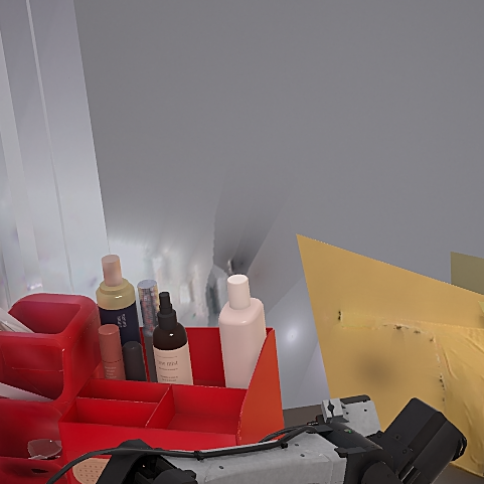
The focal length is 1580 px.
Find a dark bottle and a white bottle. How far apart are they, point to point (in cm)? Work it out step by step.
Dark bottle: at (169, 354), depth ≈ 191.0 cm
White bottle: at (246, 333), depth ≈ 188.0 cm
Offset in the image plane ≈ 9.8 cm
Depth offset = 191.0 - 188.0 = 3.0 cm
Straight-line distance = √(offset in the image plane² + depth offset²) = √(9.8² + 3.0²) = 10.2 cm
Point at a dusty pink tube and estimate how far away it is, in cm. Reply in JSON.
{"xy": [107, 349], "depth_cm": 192.6}
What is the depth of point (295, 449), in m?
1.45
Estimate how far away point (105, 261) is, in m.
1.92
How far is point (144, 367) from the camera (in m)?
1.95
